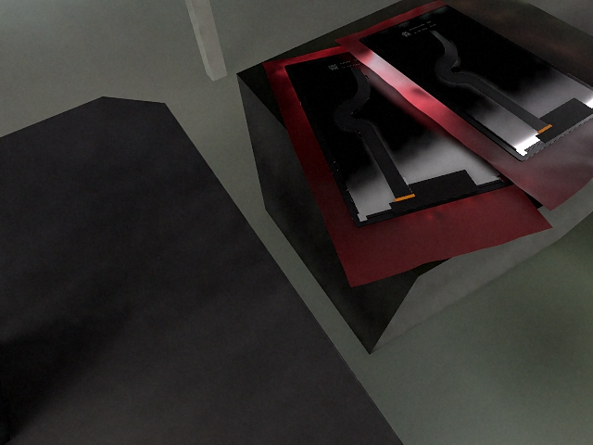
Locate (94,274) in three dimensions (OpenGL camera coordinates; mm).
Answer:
(-182, -47, -318)

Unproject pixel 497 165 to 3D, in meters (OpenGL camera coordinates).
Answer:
(0.175, 0.050, -0.307)

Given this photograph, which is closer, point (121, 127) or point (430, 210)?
point (430, 210)

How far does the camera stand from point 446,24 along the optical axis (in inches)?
16.67

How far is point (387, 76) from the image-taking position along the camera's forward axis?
0.38m

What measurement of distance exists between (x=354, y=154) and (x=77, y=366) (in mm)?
291

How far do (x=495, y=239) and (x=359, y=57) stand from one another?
24.7 cm

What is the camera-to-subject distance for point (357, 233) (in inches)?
11.24

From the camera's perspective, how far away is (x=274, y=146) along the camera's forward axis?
0.42 meters

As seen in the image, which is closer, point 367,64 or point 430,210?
point 430,210

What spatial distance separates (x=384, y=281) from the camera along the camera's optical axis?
325 mm

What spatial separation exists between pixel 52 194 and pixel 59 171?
0.101 feet

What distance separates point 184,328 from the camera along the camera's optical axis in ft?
0.95

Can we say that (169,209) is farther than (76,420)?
Yes

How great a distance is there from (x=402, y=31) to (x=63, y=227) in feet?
1.41

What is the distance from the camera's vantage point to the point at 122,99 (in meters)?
0.45

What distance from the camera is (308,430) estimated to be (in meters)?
0.25
